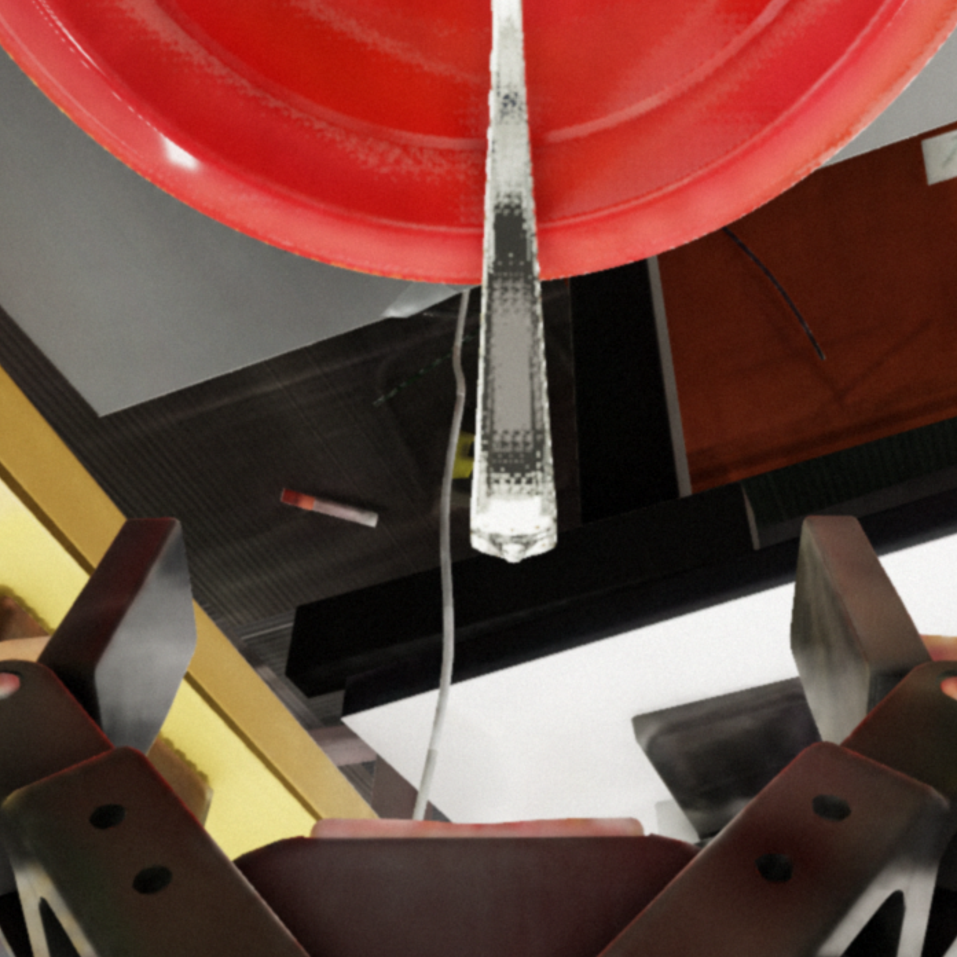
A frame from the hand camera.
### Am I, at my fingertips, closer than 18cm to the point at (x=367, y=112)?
Yes.

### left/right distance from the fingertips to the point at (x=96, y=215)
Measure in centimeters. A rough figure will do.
10cm left.

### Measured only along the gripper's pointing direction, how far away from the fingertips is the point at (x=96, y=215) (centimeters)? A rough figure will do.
12cm.

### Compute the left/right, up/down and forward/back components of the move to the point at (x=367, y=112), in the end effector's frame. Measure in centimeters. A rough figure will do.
3cm left / 5cm up / 7cm forward.

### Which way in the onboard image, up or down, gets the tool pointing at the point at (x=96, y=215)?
Up.

